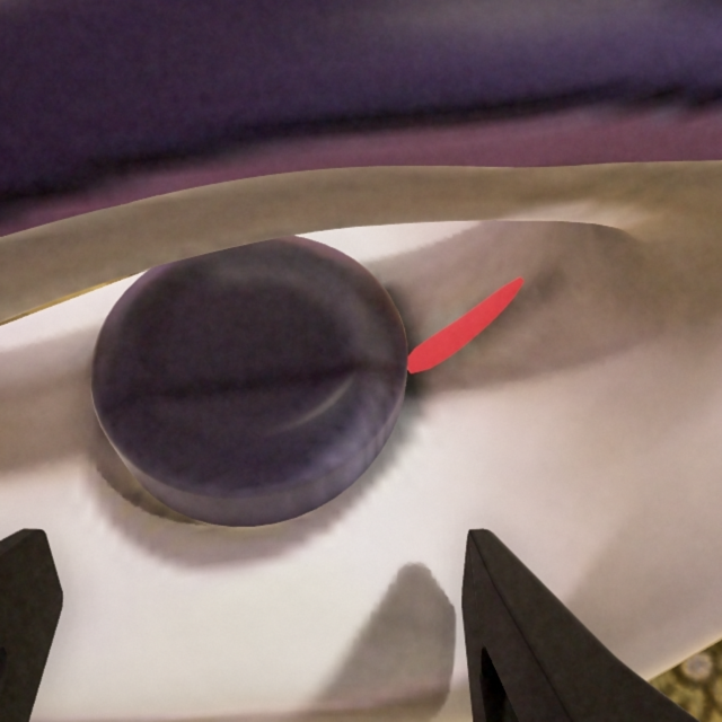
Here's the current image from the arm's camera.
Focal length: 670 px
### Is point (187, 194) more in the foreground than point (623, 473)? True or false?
True.

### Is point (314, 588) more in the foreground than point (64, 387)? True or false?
True.

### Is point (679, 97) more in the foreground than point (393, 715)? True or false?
True.

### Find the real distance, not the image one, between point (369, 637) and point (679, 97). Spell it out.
Eight centimetres.

